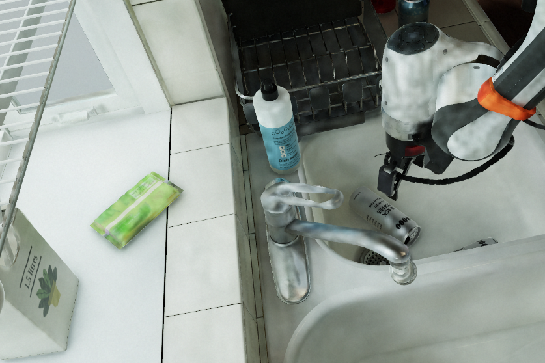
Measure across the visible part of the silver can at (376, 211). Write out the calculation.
Real size ≈ 16.2 cm
Endpoints: (351, 193), (416, 239)
Size in the image = √((416 - 351)² + (239 - 193)²) = 80 px
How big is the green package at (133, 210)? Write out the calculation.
Real size ≈ 13.2 cm
Endpoints: (104, 237), (167, 179)
Size in the image = √((167 - 104)² + (237 - 179)²) = 86 px
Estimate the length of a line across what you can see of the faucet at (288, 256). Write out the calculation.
Real size ≈ 14.0 cm
Endpoints: (282, 212), (295, 304)
Size in the image = √((295 - 282)² + (304 - 212)²) = 93 px
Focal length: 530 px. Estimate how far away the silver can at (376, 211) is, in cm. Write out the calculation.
Depth = focal length · real size / size in the image = 530 · 16.2 / 80 = 107.3 cm
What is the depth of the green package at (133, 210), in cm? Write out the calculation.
Depth = focal length · real size / size in the image = 530 · 13.2 / 86 = 81.3 cm
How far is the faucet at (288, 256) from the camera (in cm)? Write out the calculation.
Depth = focal length · real size / size in the image = 530 · 14.0 / 93 = 79.8 cm
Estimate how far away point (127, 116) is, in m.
1.01
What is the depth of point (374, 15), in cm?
108.6
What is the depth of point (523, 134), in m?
1.00
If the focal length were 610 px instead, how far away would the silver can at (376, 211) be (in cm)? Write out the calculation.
Depth = focal length · real size / size in the image = 610 · 16.2 / 80 = 123.5 cm
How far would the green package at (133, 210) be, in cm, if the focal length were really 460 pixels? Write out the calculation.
Depth = focal length · real size / size in the image = 460 · 13.2 / 86 = 70.6 cm
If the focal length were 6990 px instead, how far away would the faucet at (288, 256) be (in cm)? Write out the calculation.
Depth = focal length · real size / size in the image = 6990 · 14.0 / 93 = 1052.3 cm
